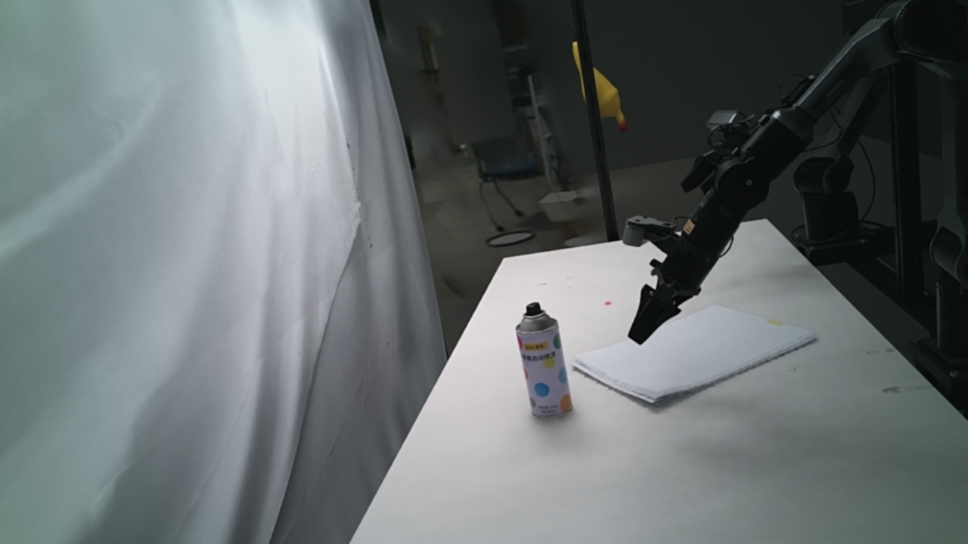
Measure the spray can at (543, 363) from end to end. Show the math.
True size ≈ 16.7 cm
Opposite edges: (532, 303), (554, 419)
Size in the image = √((554 − 532)² + (419 − 303)²) = 118 px
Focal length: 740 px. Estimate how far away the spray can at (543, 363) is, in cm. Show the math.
Depth = focal length × true size ÷ size in the image = 740 × 16.7 ÷ 118 = 104.7 cm
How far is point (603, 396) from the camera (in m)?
1.066
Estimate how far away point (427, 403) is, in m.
1.159
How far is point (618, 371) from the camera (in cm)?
111.7
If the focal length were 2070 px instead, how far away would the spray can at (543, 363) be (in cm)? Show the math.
Depth = focal length × true size ÷ size in the image = 2070 × 16.7 ÷ 118 = 293.0 cm
